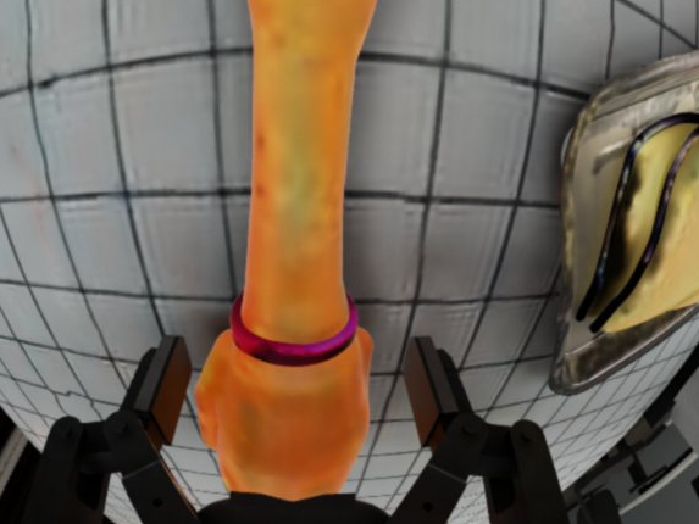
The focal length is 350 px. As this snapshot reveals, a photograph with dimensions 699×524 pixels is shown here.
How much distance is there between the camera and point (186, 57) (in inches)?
3.47

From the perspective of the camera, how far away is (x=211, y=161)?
0.355 feet

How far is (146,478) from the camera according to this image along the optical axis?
63 mm

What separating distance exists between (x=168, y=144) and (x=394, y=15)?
0.086 m

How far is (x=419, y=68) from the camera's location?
10.0 cm

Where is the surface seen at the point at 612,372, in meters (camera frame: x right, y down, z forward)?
(0.174, 0.074, 0.179)

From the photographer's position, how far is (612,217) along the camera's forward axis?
0.420 ft

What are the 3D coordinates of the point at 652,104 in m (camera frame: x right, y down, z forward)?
(0.143, -0.067, 0.108)

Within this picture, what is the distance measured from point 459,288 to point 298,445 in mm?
92

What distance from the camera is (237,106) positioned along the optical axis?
0.100 m

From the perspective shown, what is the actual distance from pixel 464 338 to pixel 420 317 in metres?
0.031

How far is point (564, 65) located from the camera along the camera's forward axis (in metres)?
0.101

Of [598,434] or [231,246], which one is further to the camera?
[598,434]

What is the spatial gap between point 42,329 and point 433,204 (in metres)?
0.211

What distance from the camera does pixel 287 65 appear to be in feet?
0.228

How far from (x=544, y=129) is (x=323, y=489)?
0.163m

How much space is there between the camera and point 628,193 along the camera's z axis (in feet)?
0.397

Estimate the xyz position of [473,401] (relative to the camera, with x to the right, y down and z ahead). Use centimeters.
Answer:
(8.0, 8.8, 20.2)

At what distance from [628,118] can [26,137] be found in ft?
0.827

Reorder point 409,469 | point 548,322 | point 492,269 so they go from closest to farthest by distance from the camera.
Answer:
point 492,269
point 548,322
point 409,469

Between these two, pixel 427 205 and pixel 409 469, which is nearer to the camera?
pixel 427 205

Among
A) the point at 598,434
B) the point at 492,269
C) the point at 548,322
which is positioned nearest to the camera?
the point at 492,269

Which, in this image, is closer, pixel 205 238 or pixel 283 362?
pixel 283 362
